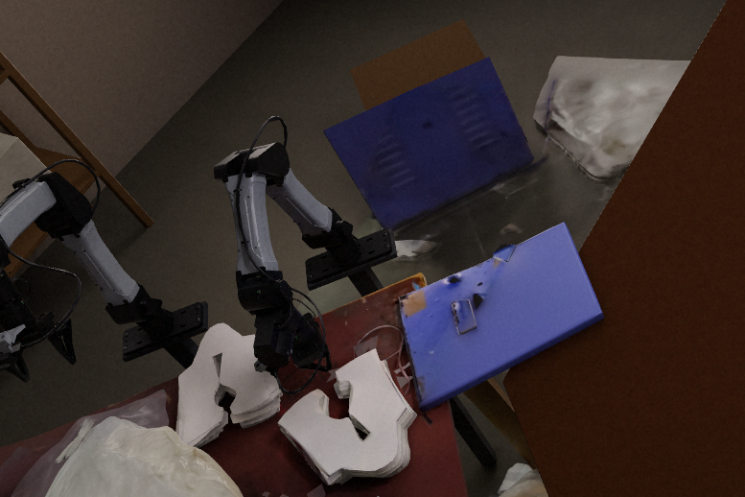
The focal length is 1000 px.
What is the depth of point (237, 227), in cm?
178.8
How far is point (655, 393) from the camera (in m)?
1.750
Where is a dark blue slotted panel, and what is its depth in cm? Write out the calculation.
Pixel: (428, 145)
Endpoints: (354, 183), (512, 110)
Span in the image = √((512 − 354)² + (183 − 110)²) = 174 px
Physical span ≈ 60.8 cm
Distance from the camera = focal length × physical span / span in the image = 1000 × 60.8 / 174 = 349.4 cm
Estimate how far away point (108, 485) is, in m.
1.770
